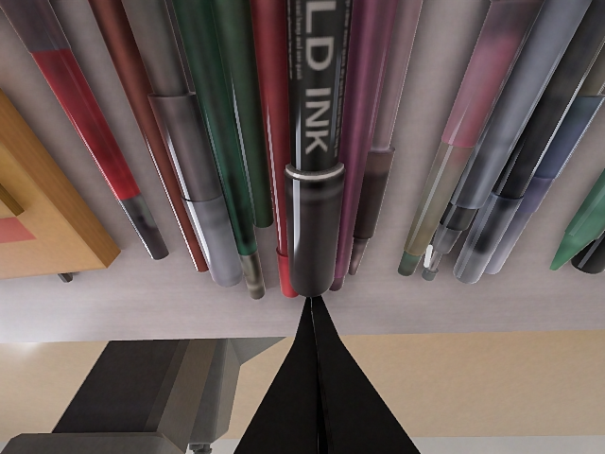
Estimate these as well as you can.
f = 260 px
Judge whether the thick black marker near x=322, y=78 lies more than 0.04 m away from the camera.
(A) Yes (B) No
-> (A)
What depth does the camera see the green pencil near x=246, y=96 at?
(A) 0.308 m (B) 0.145 m (C) 0.068 m
-> (C)
Distance of the fat grey pen near x=154, y=42 from the lens?
(A) 0.061 m (B) 0.104 m
-> (A)
What's the camera depth reading for the green writing utensil near x=190, y=21?
(A) 0.059 m (B) 0.028 m
-> (A)
Find which of point x=242, y=242 and point x=290, y=128 lies farther from the camera.
(A) point x=242, y=242 (B) point x=290, y=128
-> (A)
Has the grey blue pen near x=540, y=66 got more than 0.12 m of space between it and the camera?
(A) Yes (B) No
-> (B)
Guess how far point x=377, y=122 is from the lens.
(A) 0.226 m (B) 0.042 m (C) 0.074 m (D) 0.129 m
-> (C)
Please estimate how far the red pen near x=277, y=73 lies from the grey blue pen near x=540, y=66.
(A) 0.030 m (B) 0.062 m
-> (B)
